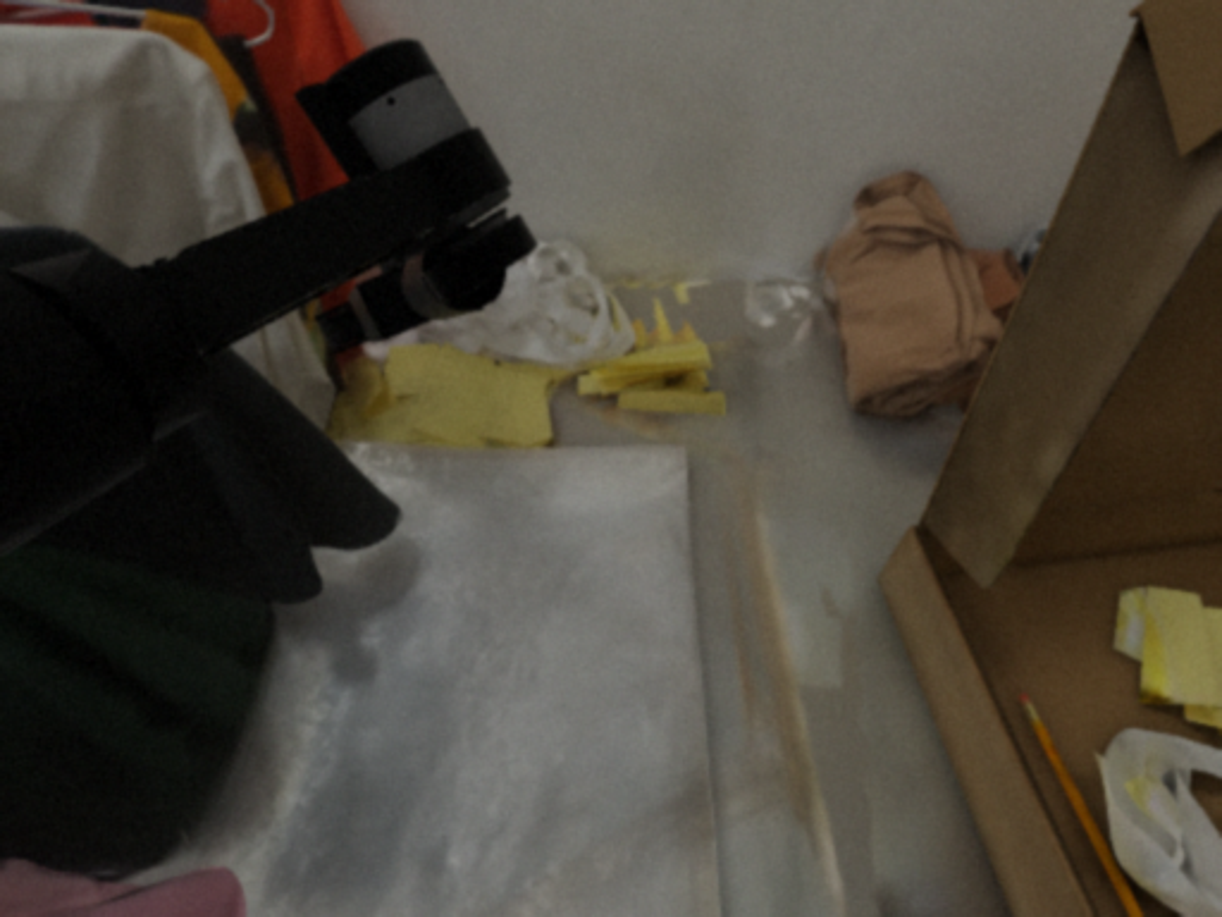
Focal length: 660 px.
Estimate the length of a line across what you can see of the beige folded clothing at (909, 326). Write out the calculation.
Actual span ≈ 23.2 cm
Opposite edges: (852, 208), (947, 405)
Apparent span = sqrt((947 - 852)^2 + (405 - 208)^2) = 219 px
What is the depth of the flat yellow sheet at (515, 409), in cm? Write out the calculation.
Actual span ≈ 7.3 cm
Opposite edges: (480, 400), (548, 419)
Apparent span = sqrt((548 - 480)^2 + (419 - 400)^2) = 71 px
Depth = focal length * actual span / apparent span = 660 * 7.3 / 71 = 67.9 cm
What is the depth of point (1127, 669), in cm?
49.7
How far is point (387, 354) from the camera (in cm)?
70.1
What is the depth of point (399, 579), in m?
0.560
